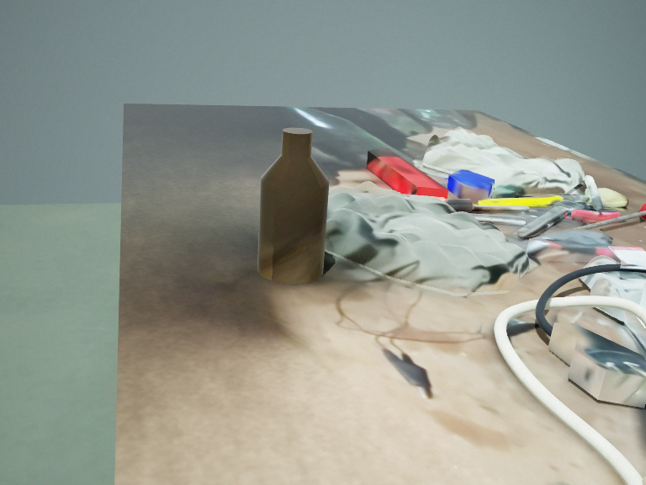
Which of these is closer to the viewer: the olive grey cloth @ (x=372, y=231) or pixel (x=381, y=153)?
That would be the olive grey cloth @ (x=372, y=231).
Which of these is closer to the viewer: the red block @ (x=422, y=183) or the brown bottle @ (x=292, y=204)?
That would be the brown bottle.
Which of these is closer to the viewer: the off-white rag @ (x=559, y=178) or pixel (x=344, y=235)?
That would be pixel (x=344, y=235).
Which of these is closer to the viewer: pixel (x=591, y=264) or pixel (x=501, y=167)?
That would be pixel (x=591, y=264).
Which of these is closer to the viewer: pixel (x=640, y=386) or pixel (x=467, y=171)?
That would be pixel (x=640, y=386).
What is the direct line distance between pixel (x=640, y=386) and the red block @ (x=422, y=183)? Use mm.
About 405 mm apart.
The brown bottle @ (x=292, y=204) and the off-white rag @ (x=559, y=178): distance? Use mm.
Estimated: 454 mm.
